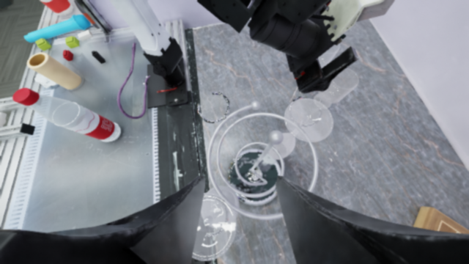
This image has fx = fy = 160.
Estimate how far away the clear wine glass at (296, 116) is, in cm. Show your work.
Physical size ≈ 6.2 cm
Opposite edges: (290, 103), (308, 142)
Size in pixels = √((308 - 290)² + (142 - 103)²) = 43 px
Distance = focal length · physical size / size in pixels = 160 · 6.2 / 43 = 23.1 cm
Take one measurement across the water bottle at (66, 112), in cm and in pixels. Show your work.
Physical size ≈ 5.7 cm
Opposite edges: (62, 126), (71, 102)
Size in pixels = √((71 - 62)² + (126 - 102)²) = 26 px
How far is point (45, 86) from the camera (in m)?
0.541
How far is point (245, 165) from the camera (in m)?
0.419
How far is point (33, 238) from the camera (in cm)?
2.3
